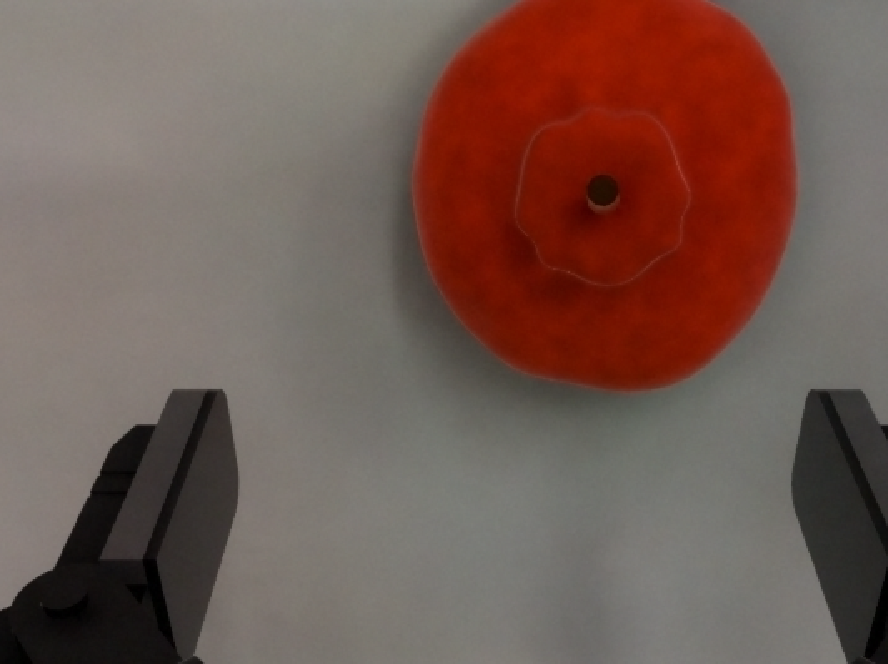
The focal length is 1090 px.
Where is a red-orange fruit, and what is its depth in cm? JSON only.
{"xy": [565, 240], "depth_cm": 19.2}
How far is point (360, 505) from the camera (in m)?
0.280
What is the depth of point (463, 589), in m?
0.284
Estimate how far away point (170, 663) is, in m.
0.113
